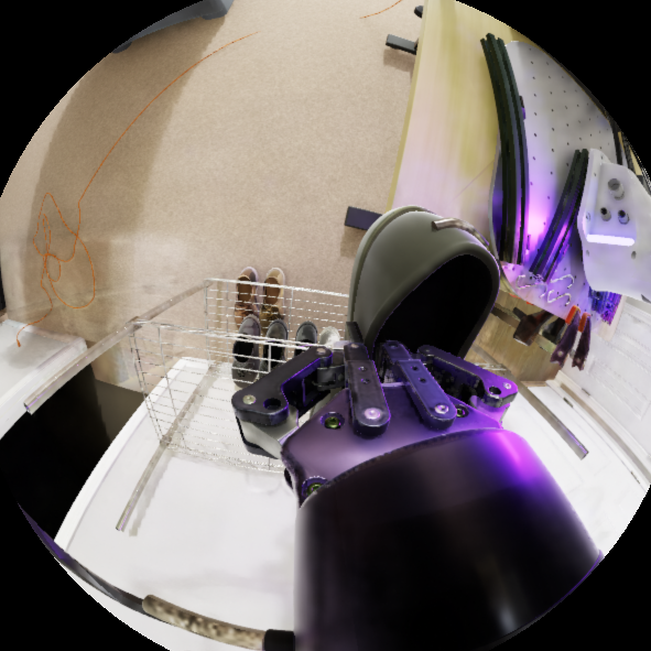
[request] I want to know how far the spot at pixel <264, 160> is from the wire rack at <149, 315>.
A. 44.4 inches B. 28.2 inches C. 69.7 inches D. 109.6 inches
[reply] B.
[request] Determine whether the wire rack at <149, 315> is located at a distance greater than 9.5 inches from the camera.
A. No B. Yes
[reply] B.
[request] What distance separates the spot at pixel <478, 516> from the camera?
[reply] 0.9 inches
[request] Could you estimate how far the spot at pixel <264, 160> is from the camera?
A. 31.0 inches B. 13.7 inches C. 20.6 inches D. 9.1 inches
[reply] A.
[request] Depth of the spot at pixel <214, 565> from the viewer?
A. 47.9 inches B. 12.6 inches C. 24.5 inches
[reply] B.
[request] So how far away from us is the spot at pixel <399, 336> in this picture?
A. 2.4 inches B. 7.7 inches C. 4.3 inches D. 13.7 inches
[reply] B.
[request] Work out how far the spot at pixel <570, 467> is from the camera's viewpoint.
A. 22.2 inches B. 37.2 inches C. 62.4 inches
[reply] A.
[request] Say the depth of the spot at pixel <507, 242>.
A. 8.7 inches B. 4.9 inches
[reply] A.
